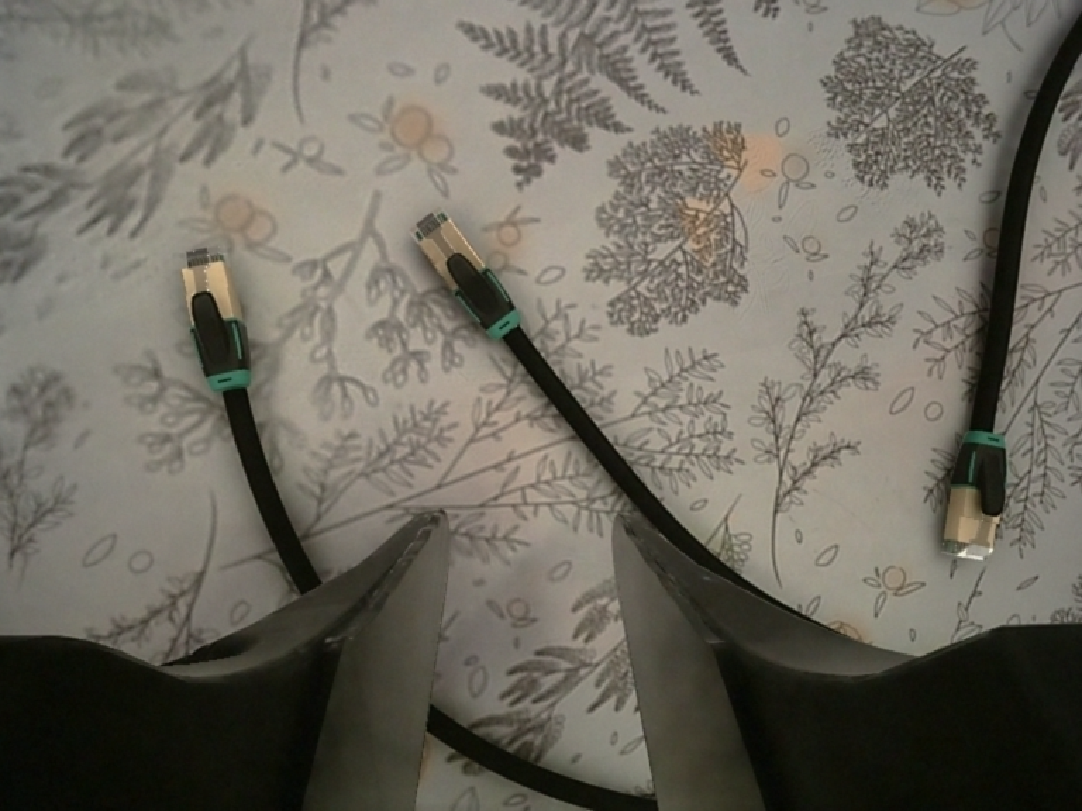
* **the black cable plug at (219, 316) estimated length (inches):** 1.6
